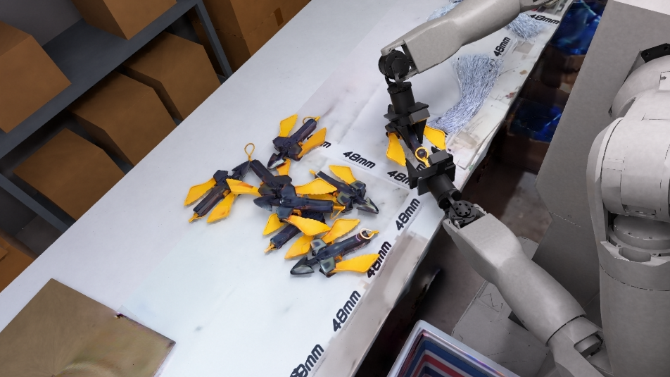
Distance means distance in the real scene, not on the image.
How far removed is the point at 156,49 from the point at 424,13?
1.42 m

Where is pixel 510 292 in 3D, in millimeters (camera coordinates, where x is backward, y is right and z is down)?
(-845, 343, 203)

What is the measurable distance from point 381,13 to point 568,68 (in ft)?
3.04

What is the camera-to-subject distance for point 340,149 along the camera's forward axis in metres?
1.31

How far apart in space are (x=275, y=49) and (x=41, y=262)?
1019mm

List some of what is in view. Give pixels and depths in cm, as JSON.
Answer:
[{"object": "toy", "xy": [312, 228], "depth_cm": 111.4}]

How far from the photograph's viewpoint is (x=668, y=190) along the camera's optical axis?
1.510 ft

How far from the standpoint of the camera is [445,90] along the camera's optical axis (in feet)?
4.56

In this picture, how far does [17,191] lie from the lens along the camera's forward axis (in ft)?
5.63

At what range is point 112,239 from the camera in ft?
4.06

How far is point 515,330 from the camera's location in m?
1.42

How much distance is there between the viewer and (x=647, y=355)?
0.58 metres

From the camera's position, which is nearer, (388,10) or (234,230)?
(234,230)

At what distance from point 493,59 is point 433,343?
93.4cm

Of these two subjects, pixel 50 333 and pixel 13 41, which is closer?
pixel 50 333

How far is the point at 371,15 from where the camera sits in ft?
5.49

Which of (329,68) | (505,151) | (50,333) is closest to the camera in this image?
(50,333)

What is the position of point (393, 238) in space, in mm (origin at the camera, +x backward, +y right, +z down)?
(-1117, 149, 128)
